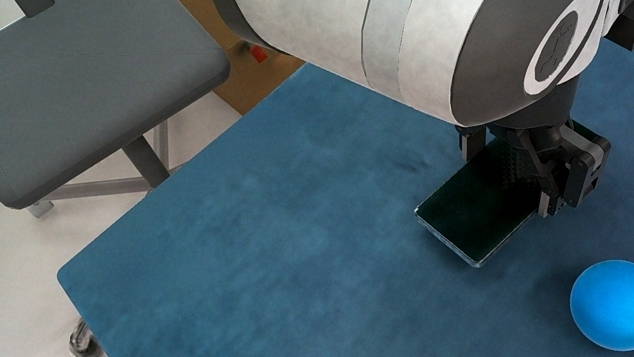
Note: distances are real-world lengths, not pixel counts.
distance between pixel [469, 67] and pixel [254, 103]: 130.1 centimetres.
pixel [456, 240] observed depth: 52.5 centimetres.
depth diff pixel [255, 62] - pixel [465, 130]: 93.6 centimetres.
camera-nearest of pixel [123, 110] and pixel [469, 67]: Pixel [469, 67].
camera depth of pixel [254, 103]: 154.1 centimetres.
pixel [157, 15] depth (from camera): 118.1 centimetres.
